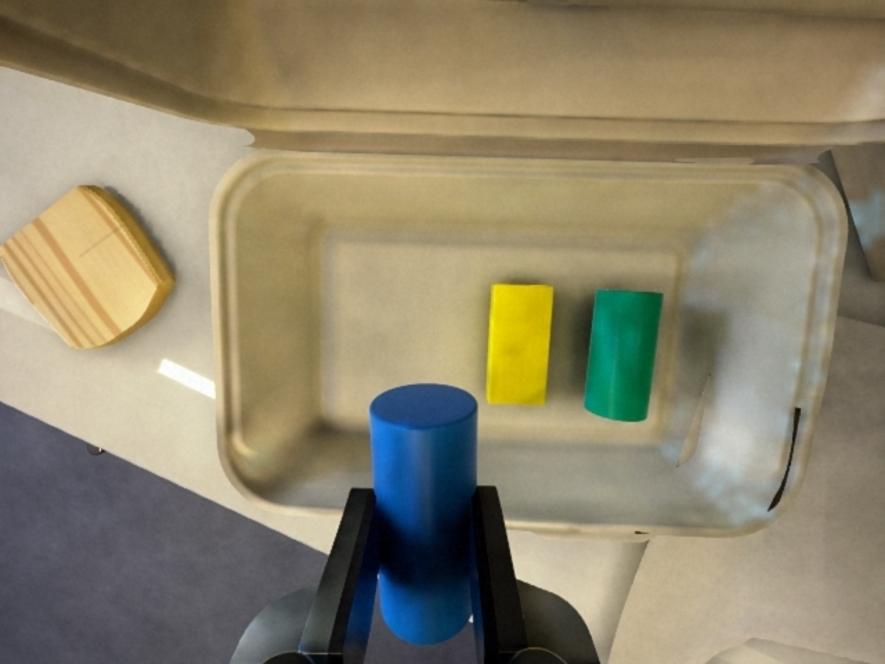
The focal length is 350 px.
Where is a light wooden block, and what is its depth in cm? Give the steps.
Pixel: (103, 292)
Edges: (37, 312), (143, 229)
Size in the image = √((143 − 37)² + (312 − 229)²) = 135 px
Physical size ≈ 6.8 cm
Distance = focal length × physical size ÷ size in the image = 350 × 6.8 ÷ 135 = 17.6 cm
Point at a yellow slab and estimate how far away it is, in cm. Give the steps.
Pixel: (530, 306)
Edges: (516, 403), (522, 285)
Size in the image = √((522 − 516)² + (403 − 285)²) = 118 px
Physical size ≈ 5.6 cm
Distance = focal length × physical size ÷ size in the image = 350 × 5.6 ÷ 118 = 16.6 cm
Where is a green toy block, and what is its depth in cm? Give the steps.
Pixel: (631, 358)
Edges: (615, 420), (630, 290)
Size in the image = √((630 − 615)² + (420 − 290)²) = 131 px
Physical size ≈ 5.6 cm
Distance = focal length × physical size ÷ size in the image = 350 × 5.6 ÷ 131 = 15.0 cm
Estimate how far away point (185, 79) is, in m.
0.092
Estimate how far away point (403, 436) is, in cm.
7.8
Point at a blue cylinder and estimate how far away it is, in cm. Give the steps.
Pixel: (444, 464)
Edges: (423, 383), (423, 644)
Size in the image = 644 − 383 = 261 px
Physical size ≈ 6.5 cm
Distance = focal length × physical size ÷ size in the image = 350 × 6.5 ÷ 261 = 8.7 cm
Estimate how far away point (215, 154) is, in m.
0.175
